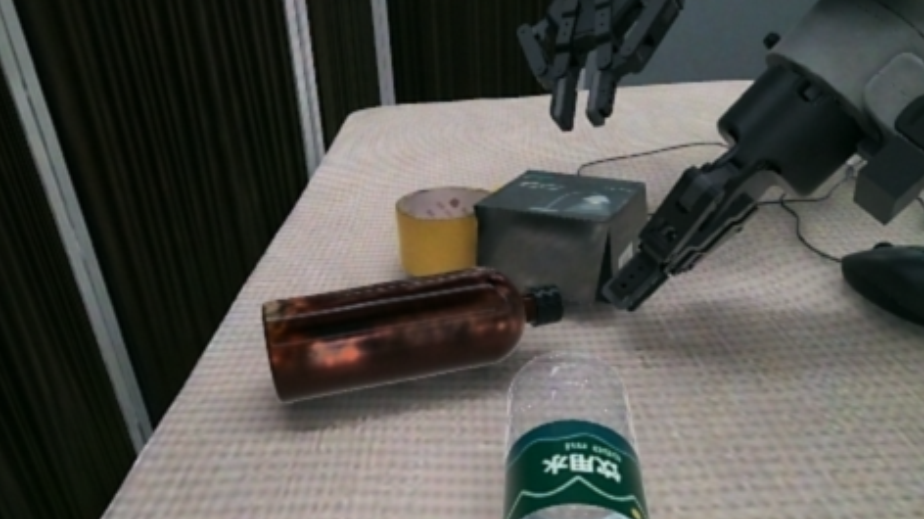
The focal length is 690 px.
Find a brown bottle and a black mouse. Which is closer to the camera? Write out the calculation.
Brown bottle: at (316, 361), depth ≈ 41.2 cm
Black mouse: at (895, 275), depth ≈ 47.6 cm
Compare the depths: 41.2 < 47.6
Answer: brown bottle
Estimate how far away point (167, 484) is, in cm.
38.8
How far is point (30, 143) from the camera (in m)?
0.904
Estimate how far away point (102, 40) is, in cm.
94.2
